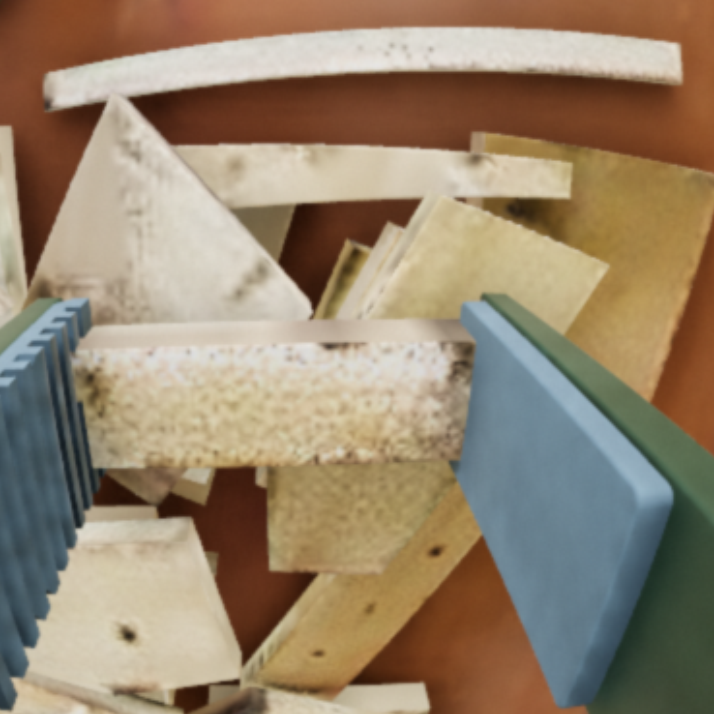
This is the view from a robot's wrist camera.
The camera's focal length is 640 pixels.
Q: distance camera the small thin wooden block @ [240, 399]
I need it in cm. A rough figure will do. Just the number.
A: 7
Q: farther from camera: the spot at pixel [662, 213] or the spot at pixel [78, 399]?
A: spot at pixel [662, 213]
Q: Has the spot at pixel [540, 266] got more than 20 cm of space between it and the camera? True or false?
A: false
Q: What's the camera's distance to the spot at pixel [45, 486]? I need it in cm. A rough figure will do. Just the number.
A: 6
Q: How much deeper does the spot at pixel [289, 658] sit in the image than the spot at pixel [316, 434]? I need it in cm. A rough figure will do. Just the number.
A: 5
